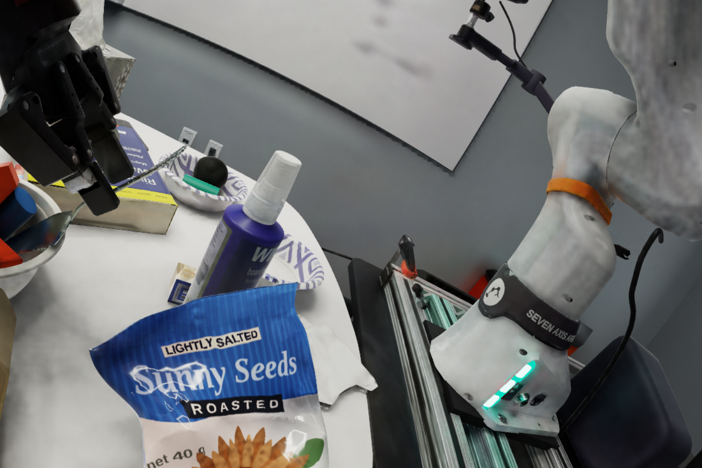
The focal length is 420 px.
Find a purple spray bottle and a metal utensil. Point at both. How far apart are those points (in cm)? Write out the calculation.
Purple spray bottle: pixel (241, 254), depth ≈ 30.8 cm
Metal utensil: pixel (29, 238), depth ≈ 30.5 cm
Gap across the image ≈ 18.6 cm
Depth gap = 30.8 − 30.5 = 0.3 cm
Straight-line distance = √(gap across the image² + depth gap²) = √(18.6² + 0.3²) = 18.6 cm
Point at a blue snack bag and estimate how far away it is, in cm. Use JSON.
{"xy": [232, 395], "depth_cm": 23.5}
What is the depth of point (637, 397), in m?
0.402
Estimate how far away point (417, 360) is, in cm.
47.9
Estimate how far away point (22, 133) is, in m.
0.182
